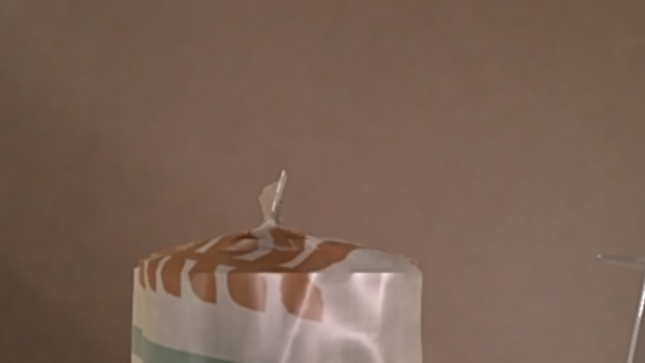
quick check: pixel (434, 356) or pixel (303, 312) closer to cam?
pixel (303, 312)
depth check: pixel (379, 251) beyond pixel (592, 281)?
No.
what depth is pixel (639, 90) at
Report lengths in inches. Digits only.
17.9
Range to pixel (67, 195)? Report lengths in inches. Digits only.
17.6
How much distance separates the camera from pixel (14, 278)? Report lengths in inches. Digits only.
17.5
